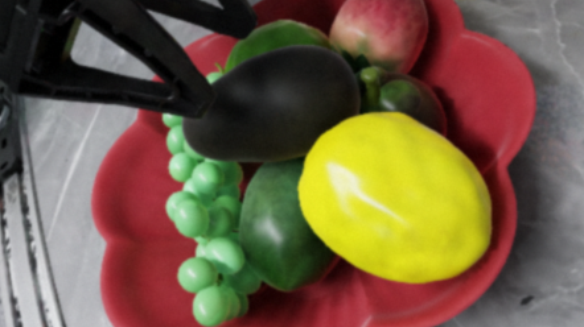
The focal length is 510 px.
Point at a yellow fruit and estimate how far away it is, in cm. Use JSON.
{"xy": [386, 215], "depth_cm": 17.3}
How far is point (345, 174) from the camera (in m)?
0.183
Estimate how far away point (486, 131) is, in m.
0.245
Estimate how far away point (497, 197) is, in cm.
20.0
